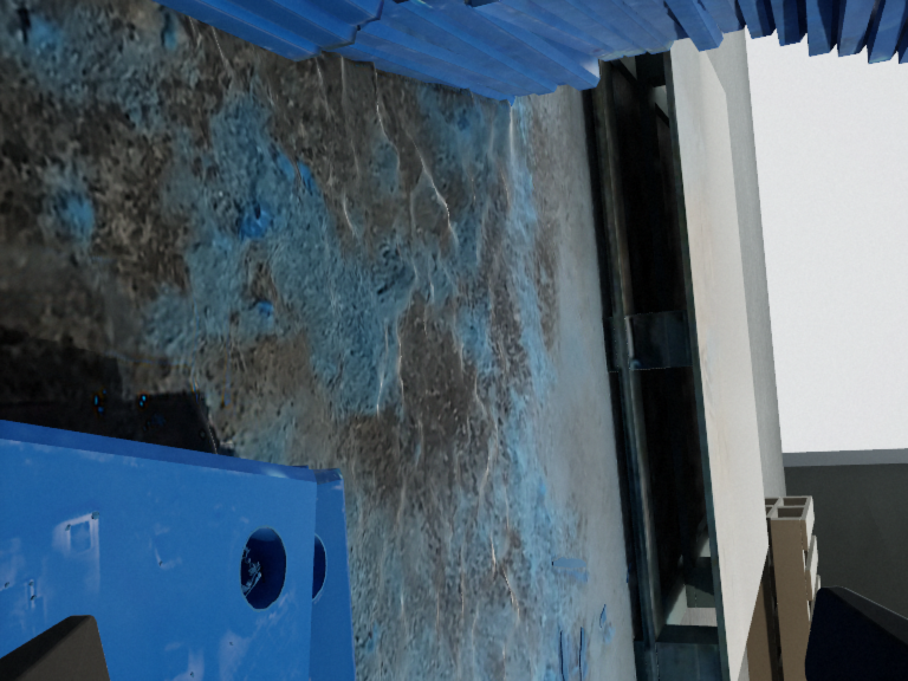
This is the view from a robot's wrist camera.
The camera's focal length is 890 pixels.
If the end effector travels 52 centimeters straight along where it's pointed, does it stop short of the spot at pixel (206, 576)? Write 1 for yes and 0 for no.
0
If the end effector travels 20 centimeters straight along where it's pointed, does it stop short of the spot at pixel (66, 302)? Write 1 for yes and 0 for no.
1
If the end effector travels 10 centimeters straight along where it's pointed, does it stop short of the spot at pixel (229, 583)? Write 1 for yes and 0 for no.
1
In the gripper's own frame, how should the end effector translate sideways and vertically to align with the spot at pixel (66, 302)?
Left: 20.2 centimeters, down: 9.5 centimeters
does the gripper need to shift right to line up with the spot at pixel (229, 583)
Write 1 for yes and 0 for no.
0
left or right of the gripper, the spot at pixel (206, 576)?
Left
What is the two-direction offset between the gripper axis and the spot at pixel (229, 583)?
Left: 9.6 centimeters, down: 18.4 centimeters
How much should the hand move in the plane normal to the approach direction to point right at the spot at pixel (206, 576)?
Left: 10.3 centimeters, down: 17.2 centimeters
